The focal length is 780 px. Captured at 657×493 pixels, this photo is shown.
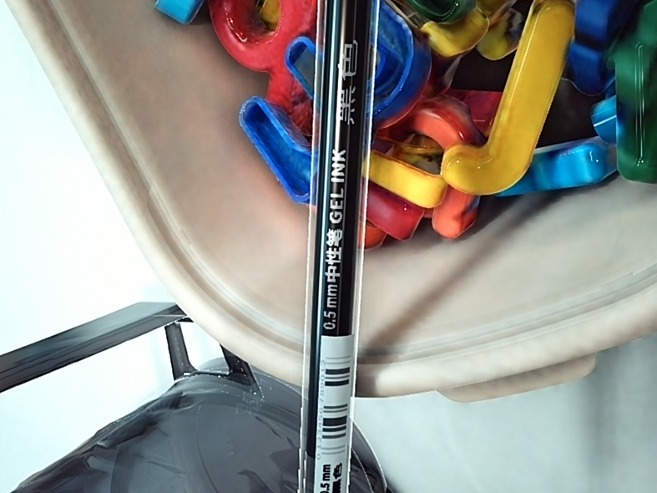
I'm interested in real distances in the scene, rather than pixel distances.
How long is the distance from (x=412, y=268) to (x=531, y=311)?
0.04 m

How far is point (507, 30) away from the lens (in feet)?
0.42

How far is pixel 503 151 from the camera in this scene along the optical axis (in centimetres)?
12.4

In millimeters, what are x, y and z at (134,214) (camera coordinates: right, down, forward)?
(-33, -5, 134)

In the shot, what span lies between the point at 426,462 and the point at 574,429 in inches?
1.57

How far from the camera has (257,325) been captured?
0.436ft

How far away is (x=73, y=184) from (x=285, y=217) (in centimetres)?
9.6

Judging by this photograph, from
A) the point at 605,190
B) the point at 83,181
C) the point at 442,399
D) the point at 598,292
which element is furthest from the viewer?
the point at 83,181

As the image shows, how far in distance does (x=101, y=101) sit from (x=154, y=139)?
1.1cm

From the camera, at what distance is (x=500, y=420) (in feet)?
0.56

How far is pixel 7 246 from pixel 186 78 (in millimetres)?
131

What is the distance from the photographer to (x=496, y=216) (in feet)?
0.47

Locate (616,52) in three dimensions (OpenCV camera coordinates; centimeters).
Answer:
(4.1, -2.7, 11.0)

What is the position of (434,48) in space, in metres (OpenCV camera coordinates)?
(0.017, -0.032, 0.126)

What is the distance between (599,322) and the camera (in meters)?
0.10

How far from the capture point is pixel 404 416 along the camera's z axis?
185 mm

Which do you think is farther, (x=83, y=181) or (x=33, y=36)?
(x=83, y=181)

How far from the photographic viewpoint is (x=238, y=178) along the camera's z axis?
0.15 metres

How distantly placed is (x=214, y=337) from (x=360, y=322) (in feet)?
0.08

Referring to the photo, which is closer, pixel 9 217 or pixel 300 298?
pixel 300 298

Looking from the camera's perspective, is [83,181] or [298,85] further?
[83,181]

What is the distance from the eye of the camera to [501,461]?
0.17 metres

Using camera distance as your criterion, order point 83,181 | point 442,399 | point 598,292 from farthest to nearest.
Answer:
point 83,181, point 442,399, point 598,292
